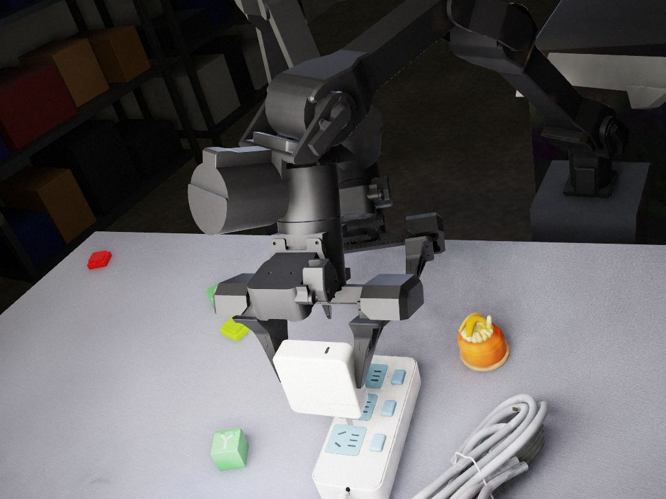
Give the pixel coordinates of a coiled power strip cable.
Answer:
(512, 451)

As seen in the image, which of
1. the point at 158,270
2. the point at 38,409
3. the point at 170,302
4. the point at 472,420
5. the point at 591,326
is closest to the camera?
the point at 472,420

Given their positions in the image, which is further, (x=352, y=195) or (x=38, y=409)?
(x=38, y=409)

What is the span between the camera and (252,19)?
0.917m

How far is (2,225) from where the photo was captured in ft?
7.492

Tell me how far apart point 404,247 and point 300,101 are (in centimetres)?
44.1

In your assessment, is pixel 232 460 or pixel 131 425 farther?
pixel 131 425

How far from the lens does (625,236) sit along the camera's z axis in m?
0.891

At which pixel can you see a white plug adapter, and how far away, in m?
(325, 366), 0.576 m

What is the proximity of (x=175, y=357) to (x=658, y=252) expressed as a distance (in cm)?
61.7

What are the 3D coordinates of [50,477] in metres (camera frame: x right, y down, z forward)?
(-0.314, 0.254, 0.727)

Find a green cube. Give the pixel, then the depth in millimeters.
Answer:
[225,457], 665 millimeters

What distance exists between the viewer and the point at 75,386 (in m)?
0.846

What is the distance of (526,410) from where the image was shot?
0.601 m

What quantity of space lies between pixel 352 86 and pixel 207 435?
1.372ft

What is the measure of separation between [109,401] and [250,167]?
442 mm

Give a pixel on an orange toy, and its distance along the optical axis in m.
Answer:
(475,347), 0.697 m

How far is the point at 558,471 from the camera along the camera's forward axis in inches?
23.15

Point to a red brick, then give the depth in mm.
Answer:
(101, 262), 1079 mm

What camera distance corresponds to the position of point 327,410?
0.612 metres

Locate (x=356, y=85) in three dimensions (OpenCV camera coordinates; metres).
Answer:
(0.020, -0.136, 0.541)

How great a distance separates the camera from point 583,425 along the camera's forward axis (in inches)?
24.45
